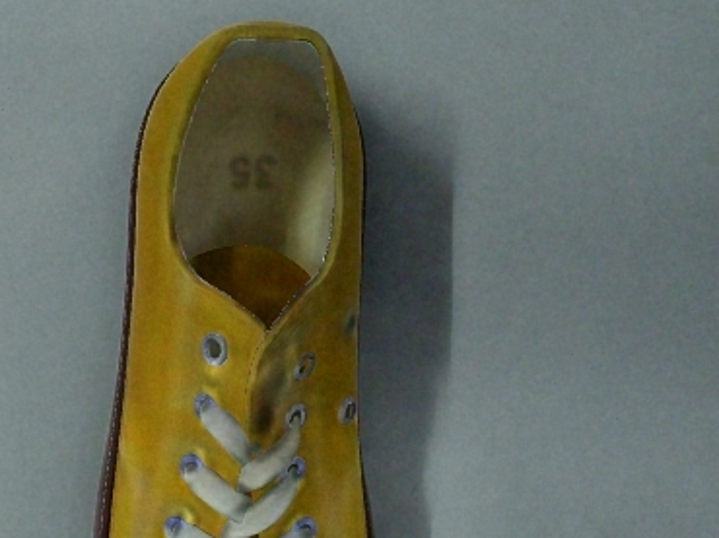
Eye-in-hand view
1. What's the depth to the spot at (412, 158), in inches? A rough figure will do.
Maybe 10 in.
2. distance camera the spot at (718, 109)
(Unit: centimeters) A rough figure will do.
It's roughly 28 cm from the lens.
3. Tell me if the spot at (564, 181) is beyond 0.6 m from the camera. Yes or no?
no
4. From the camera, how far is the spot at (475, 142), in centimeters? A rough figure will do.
The camera is 27 cm from the spot at (475, 142).
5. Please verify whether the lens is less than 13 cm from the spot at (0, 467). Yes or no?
no
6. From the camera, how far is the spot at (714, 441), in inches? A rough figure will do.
Estimated at 11 in.
